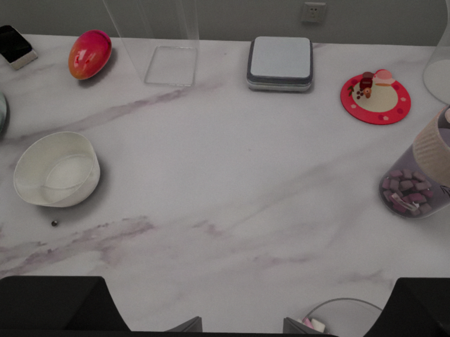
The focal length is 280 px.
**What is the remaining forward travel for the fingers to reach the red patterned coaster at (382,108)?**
about 37.5 cm

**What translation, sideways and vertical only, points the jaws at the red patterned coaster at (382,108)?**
right: 24.0 cm, up: 5.2 cm

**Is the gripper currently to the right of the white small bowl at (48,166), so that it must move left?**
yes

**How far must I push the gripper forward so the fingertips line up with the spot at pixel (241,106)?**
about 39.4 cm

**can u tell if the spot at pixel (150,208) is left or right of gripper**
left

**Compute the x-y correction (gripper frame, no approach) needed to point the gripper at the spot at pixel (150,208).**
left: 13.0 cm, down: 7.6 cm

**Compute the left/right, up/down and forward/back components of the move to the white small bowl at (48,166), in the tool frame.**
left: 30.4 cm, down: 3.1 cm, forward: 30.1 cm

